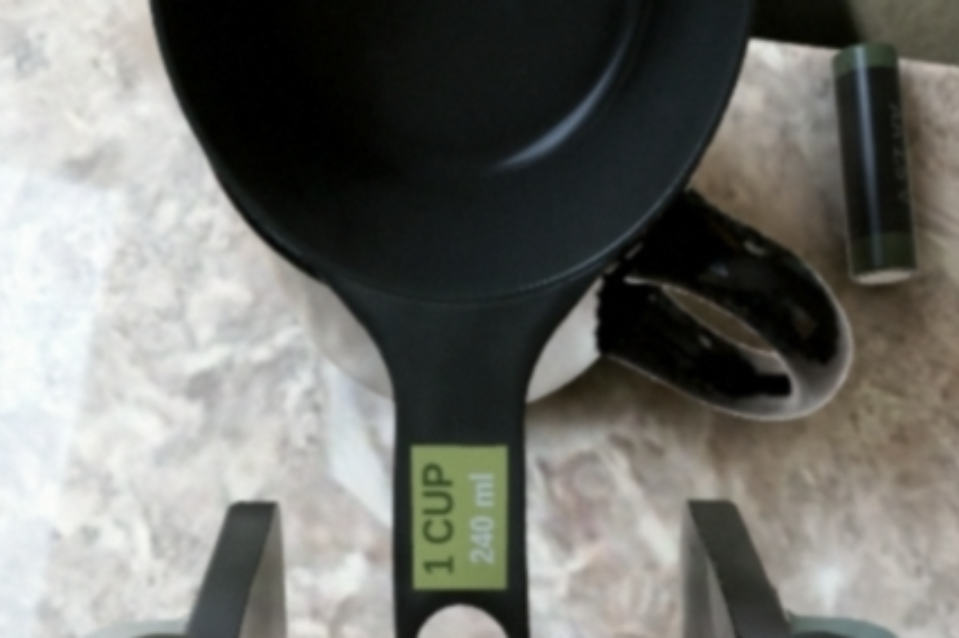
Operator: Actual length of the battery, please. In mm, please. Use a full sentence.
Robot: The longest visible dimension of the battery is 51 mm.
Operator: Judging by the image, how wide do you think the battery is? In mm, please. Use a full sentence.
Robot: To grasp the battery, the gripper must open about 14 mm.
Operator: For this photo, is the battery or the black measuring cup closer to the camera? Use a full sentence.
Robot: Between the black measuring cup and the battery, the nearer to the camera turns out to be the black measuring cup.
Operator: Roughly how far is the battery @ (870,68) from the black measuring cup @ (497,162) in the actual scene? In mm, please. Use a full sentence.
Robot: The estimated distance from the black measuring cup @ (497,162) to the battery @ (870,68) is 110 mm.
